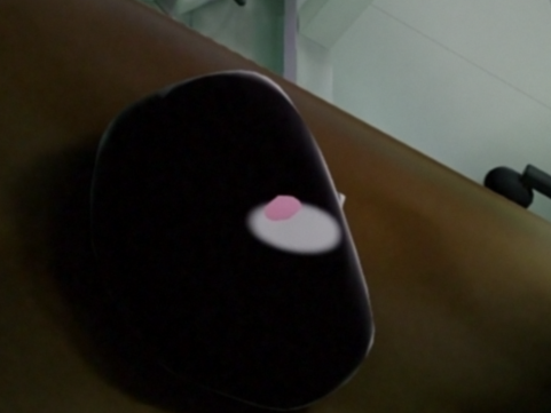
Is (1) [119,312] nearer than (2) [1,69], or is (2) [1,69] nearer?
(1) [119,312]

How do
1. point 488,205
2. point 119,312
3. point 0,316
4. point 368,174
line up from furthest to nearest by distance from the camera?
point 488,205, point 368,174, point 119,312, point 0,316

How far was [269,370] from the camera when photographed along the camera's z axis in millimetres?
430

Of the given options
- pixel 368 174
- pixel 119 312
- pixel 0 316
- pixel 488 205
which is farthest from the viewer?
pixel 488 205

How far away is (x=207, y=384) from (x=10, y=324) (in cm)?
5.9

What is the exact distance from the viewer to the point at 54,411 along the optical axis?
0.402 m

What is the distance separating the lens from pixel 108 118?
1.640 feet

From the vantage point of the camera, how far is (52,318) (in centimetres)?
42.4

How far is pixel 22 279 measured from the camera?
1.400 feet

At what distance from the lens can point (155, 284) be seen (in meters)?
0.422

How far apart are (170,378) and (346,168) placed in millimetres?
158

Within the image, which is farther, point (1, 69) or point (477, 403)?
point (477, 403)

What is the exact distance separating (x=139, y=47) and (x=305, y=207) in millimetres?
112

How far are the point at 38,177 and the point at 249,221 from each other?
6.9 centimetres

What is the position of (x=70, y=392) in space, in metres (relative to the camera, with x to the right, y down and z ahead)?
(-0.056, 0.051, 0.409)

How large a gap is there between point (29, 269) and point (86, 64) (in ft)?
0.346

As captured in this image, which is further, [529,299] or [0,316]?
[529,299]

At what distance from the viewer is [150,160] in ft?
1.431

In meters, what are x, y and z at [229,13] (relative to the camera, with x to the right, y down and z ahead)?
(-0.065, -0.273, 2.100)

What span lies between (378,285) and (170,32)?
123mm

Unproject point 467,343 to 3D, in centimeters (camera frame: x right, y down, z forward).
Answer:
(7.0, 5.0, 54.0)

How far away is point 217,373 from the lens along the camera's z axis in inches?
16.75

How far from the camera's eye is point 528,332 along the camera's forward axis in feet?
1.870
